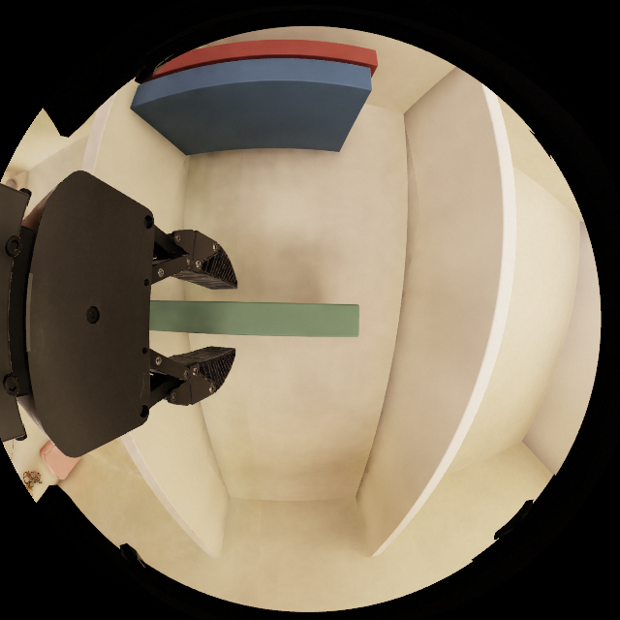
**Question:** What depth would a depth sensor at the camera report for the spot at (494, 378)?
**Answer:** 43.1 centimetres

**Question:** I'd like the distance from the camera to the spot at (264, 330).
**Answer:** 17.2 centimetres

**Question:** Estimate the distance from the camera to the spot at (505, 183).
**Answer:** 13.2 centimetres

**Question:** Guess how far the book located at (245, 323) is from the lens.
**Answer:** 17.1 centimetres

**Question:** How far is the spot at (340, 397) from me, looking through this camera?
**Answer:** 39.6 centimetres

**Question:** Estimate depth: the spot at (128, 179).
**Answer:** 15.4 centimetres

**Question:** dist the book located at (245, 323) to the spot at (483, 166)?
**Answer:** 26.6 centimetres

